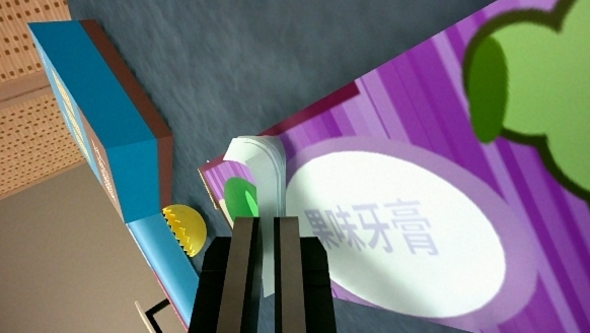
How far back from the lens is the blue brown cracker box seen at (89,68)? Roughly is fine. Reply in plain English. From the viewpoint of this photo, the blue brown cracker box seen at (89,68) is 0.32 m away.
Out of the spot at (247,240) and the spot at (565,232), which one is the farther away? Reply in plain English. Out of the spot at (247,240) and the spot at (565,232), the one further from the camera is the spot at (247,240).
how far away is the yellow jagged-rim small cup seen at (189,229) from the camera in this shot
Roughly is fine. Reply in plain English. The z-distance from the camera to the yellow jagged-rim small cup seen at (189,229) is 0.33 m.
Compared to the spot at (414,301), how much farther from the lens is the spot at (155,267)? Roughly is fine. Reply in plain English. The spot at (155,267) is farther from the camera than the spot at (414,301) by 0.39 m.
